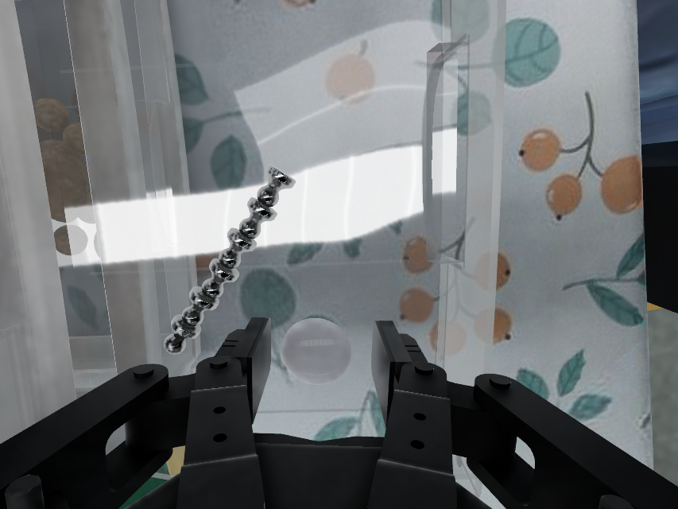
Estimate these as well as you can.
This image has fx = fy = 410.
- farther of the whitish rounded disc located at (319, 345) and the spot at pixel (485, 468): The whitish rounded disc located at (319, 345)
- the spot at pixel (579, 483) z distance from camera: 7.9 centimeters
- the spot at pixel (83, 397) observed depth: 9.2 centimeters
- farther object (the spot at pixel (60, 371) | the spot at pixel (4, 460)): The spot at pixel (60, 371)
